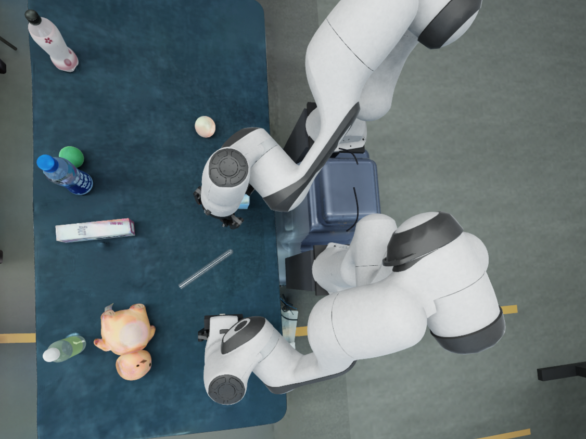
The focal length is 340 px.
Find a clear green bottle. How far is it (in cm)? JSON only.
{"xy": [77, 345], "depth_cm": 93.3}
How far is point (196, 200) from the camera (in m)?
0.85
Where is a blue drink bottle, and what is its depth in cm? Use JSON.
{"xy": [77, 179], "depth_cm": 92.8}
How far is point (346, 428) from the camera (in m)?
1.91
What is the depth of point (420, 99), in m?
2.16
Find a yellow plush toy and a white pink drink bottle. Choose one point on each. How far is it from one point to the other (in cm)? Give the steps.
Yellow plush toy: at (136, 329), depth ≈ 93.4 cm
White pink drink bottle: at (45, 34), depth ≈ 87.9 cm
Difference in the image plane ≈ 80.4 cm
Depth difference = 93.4 − 87.9 = 5.5 cm
Total distance = √(difference in the image plane² + depth difference²) = √(80.4² + 5.5²) = 80.6 cm
